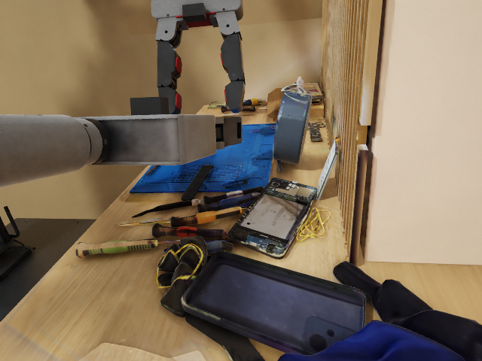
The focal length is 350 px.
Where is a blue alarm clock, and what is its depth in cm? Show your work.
Pixel: (300, 104)
Endpoints: (286, 162), (299, 76)
Size in pixels = sqrt((299 - 286)^2 + (162 - 76)^2) = 87 px
True size: about 13.6 cm
Distance from the camera = focal length * true size / size in pixels = 350 * 13.6 / 87 = 54.7 cm
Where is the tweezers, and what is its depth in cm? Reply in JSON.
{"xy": [123, 223], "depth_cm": 48.2}
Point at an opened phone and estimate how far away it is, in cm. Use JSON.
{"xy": [288, 208], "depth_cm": 47.2}
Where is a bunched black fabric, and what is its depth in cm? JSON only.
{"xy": [193, 250], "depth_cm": 38.8}
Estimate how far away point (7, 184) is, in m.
0.227
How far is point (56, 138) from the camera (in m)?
0.251
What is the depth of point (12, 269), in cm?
97.5
